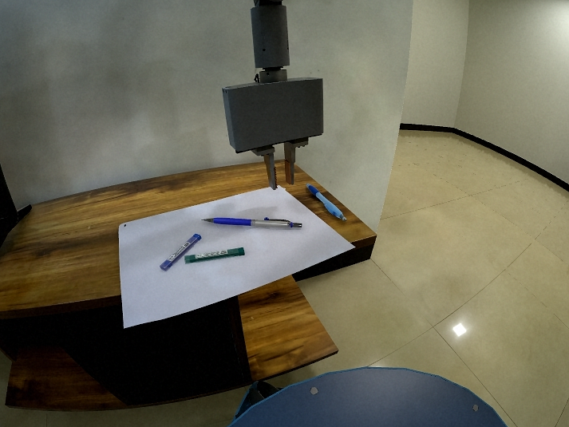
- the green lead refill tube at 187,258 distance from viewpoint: 12 inches.
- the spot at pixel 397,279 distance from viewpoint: 35 inches.
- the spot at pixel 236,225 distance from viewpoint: 15 inches.
